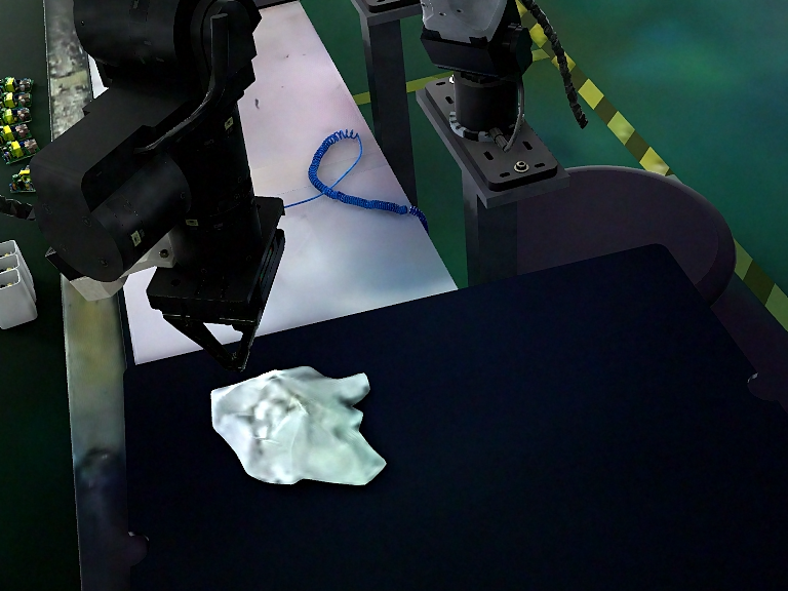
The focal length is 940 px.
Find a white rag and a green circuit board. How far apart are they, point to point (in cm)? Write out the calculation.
White rag: at (289, 429), depth: about 75.0 cm
Green circuit board: at (29, 146), depth: about 114.2 cm
Difference across the image: about 46.1 cm
Depth difference = 114.2 - 75.0 = 39.2 cm
Distance = sqrt(difference across the image^2 + depth difference^2) = sqrt(46.1^2 + 39.2^2) = 60.5 cm
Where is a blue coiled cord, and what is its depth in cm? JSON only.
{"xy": [352, 199], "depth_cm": 97.4}
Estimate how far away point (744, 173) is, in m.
2.164
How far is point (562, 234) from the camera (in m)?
1.354
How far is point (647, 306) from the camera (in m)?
0.825
